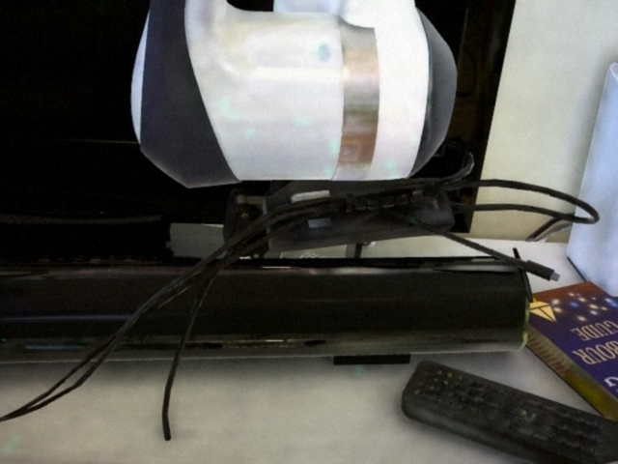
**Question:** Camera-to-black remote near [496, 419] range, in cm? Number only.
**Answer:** 50.1

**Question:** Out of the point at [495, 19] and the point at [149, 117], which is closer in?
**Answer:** point at [149, 117]

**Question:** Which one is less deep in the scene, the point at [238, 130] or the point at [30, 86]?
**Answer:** point at [238, 130]

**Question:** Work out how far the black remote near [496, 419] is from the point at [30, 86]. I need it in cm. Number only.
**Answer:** 48.0

